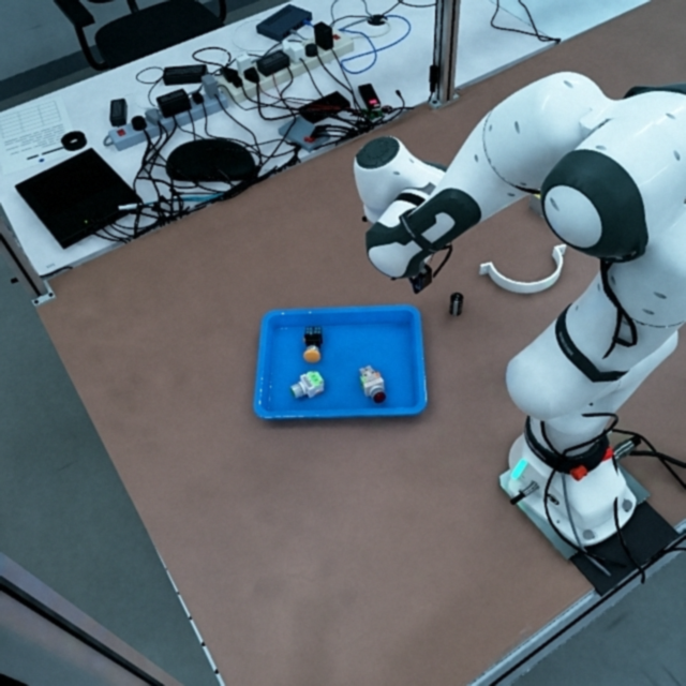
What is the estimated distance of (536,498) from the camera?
1.173 m

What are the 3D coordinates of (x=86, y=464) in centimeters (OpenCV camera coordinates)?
(-80.9, 38.4, 215.7)

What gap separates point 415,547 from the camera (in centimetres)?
116.2

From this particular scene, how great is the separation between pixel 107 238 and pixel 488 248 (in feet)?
2.943

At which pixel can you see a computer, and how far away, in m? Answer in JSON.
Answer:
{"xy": [101, 187], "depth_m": 1.736}

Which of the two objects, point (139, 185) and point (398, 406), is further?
point (139, 185)

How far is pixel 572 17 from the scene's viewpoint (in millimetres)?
2106

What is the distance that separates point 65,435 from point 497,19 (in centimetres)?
190.5

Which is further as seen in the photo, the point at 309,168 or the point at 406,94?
the point at 406,94

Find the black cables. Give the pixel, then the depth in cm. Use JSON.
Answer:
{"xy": [248, 183], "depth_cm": 172.5}

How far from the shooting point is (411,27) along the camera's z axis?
7.008 feet

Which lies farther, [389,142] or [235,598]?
[235,598]

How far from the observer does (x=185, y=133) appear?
1.894 m

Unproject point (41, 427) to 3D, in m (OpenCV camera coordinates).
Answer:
(-0.993, 0.277, 2.252)

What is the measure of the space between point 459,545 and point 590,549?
8.45 inches

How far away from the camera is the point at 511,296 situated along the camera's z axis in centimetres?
146.9

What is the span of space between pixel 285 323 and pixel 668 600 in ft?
4.151

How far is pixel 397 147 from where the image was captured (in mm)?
1015

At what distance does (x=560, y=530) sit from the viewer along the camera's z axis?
1141 mm

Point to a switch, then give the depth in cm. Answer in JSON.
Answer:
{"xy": [312, 353], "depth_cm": 137.3}
